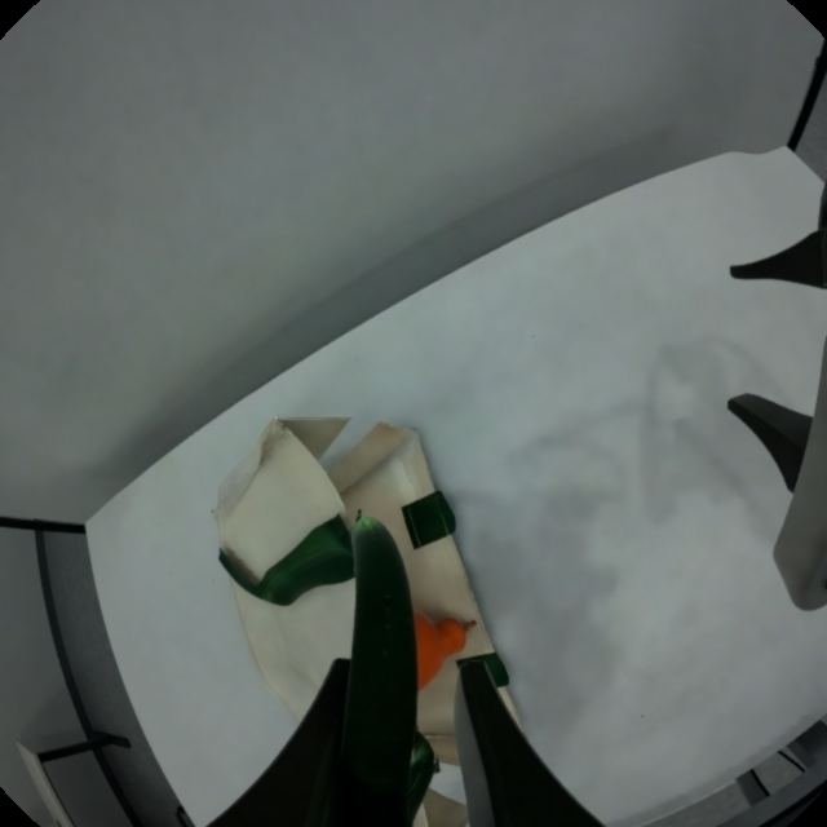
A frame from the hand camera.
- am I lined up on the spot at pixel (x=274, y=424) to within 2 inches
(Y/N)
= N.
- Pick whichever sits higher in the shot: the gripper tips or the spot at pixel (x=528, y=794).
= The gripper tips.
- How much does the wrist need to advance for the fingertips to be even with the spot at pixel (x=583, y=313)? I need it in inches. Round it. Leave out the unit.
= 11
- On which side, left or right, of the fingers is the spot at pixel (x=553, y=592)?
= right
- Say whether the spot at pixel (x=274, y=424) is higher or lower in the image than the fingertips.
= Higher.
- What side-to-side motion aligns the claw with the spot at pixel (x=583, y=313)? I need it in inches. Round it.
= 6 right
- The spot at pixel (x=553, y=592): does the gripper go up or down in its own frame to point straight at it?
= down
